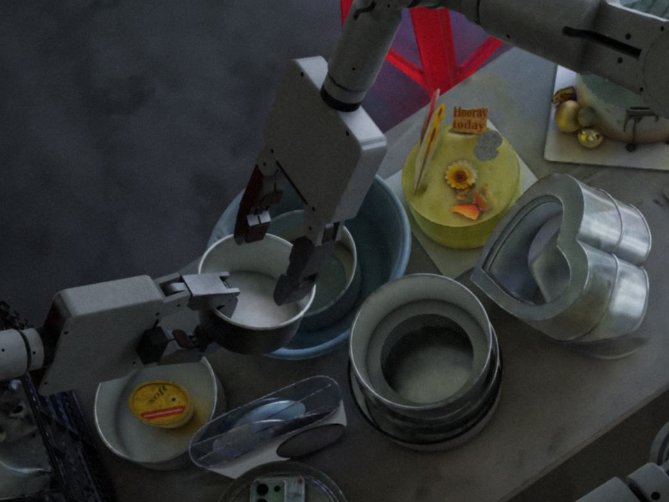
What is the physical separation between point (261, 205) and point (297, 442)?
397 mm

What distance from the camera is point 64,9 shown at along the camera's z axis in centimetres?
302.1

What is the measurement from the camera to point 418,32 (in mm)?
2418

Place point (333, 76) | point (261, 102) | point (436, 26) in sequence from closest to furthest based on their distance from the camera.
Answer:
point (333, 76) < point (436, 26) < point (261, 102)

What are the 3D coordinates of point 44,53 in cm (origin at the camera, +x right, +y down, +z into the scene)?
(-75.4, -51.2, 297.5)

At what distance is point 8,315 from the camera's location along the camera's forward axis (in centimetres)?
166.6

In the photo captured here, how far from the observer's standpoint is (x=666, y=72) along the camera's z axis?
3.132 feet

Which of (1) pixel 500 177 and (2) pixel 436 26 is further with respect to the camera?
(2) pixel 436 26

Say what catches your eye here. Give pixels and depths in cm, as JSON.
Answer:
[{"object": "yellow oval tub", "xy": [148, 404], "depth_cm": 173.2}, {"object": "silver heart shaped pan", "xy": [601, 248], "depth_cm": 159.9}]

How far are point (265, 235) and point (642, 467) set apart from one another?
63.0 cm

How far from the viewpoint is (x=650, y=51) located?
966 millimetres

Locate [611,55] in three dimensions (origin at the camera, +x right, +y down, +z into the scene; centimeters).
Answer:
(24.0, -16.9, 99.6)

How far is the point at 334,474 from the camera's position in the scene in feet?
5.497

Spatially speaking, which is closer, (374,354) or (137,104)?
(374,354)

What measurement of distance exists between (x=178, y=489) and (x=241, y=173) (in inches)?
44.29

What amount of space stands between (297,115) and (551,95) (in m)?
0.690

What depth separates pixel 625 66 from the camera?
0.985 meters

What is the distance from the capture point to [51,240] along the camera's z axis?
2.740 meters
